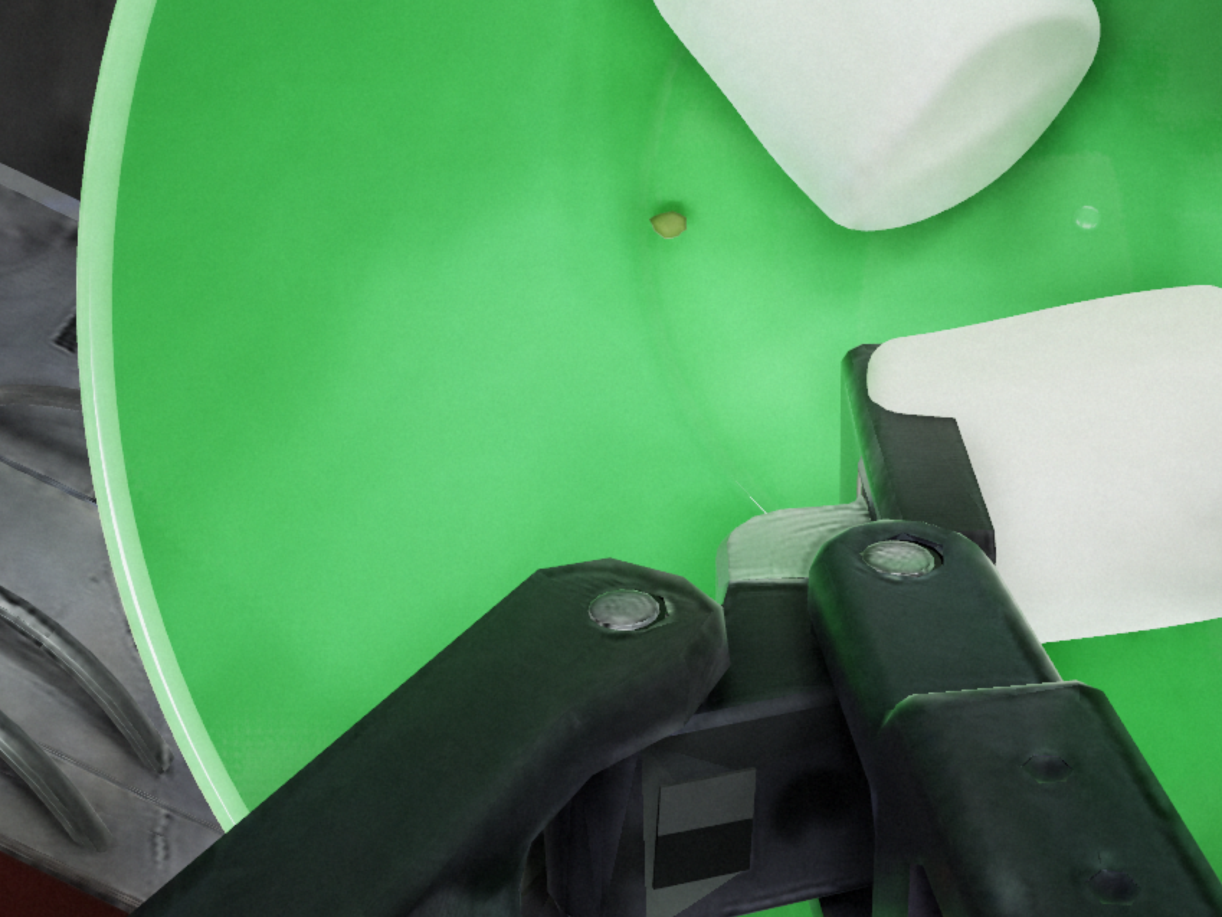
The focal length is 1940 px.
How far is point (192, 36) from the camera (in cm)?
13.6
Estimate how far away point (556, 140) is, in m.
0.184
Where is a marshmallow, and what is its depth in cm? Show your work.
Location: (1183, 484)
Opposite edges: (1058, 306), (1122, 633)
Apparent size = sqrt((1122 - 1058)^2 + (633 - 306)^2) = 333 px
Real size ≈ 2.7 cm
Distance from the camera = focal length * real size / apparent size = 1940 * 2.7 / 333 = 15.7 cm
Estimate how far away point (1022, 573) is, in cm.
14.9
